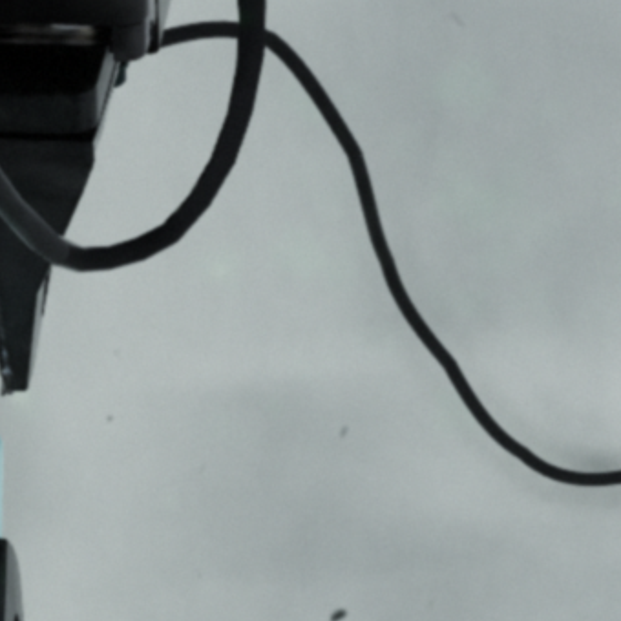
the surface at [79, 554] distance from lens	652 mm
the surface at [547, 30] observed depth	665 mm
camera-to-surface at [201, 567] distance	649 mm
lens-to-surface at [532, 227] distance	657 mm
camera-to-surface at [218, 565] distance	649 mm
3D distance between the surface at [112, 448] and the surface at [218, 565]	43 mm
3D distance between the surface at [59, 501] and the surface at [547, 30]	183 mm
